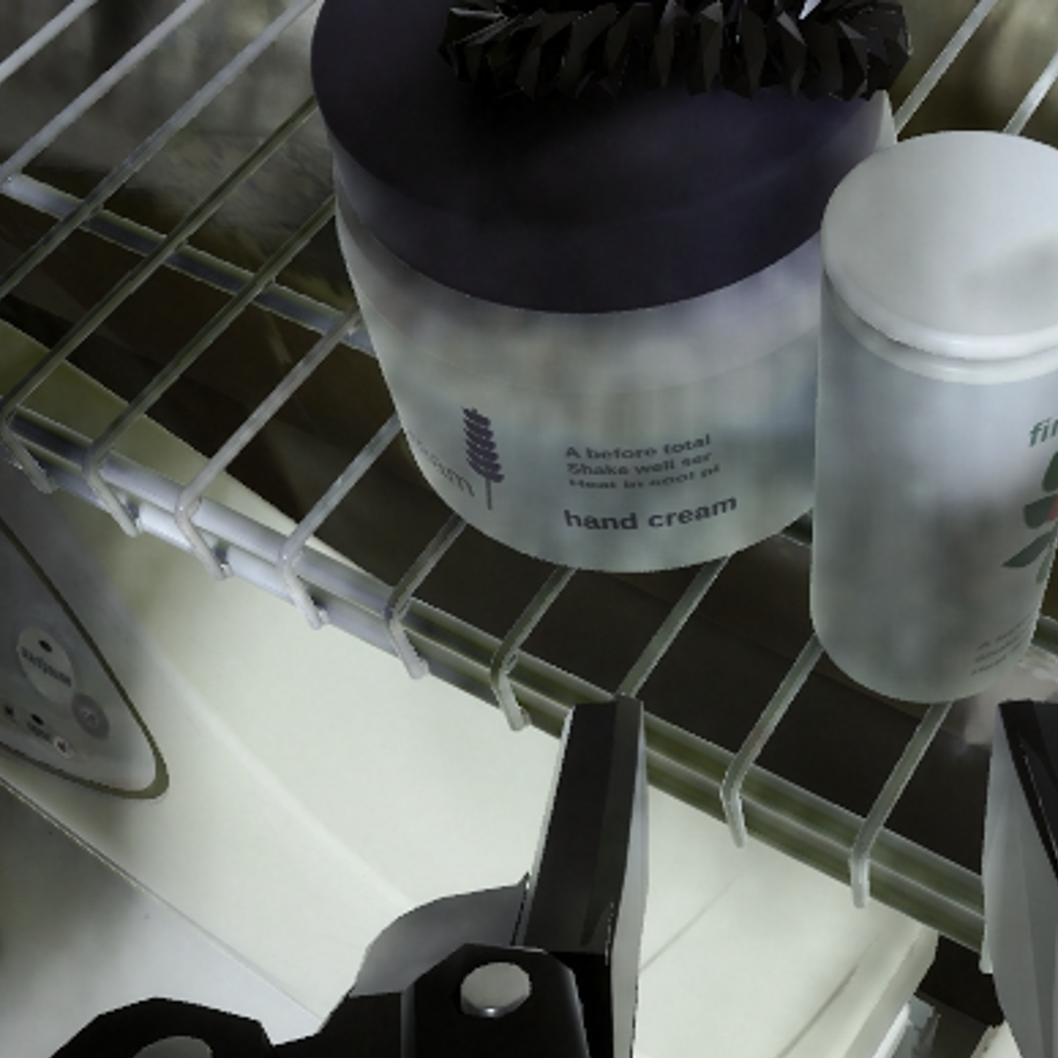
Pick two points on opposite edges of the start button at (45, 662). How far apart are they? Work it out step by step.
Actual size ≈ 3.0 cm
Opposite edges: (28, 627), (65, 702)
Size in pixels = √((65 - 28)² + (702 - 627)²) = 84 px
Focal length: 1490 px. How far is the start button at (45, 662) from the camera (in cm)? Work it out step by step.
Distance = focal length × actual size / size in pixels = 1490 × 3.0 / 84 = 53.2 cm
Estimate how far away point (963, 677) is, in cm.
25.5
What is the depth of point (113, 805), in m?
0.557
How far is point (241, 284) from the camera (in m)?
0.328
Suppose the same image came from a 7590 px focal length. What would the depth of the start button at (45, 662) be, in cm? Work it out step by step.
Distance = focal length × actual size / size in pixels = 7590 × 3.0 / 84 = 271.1 cm
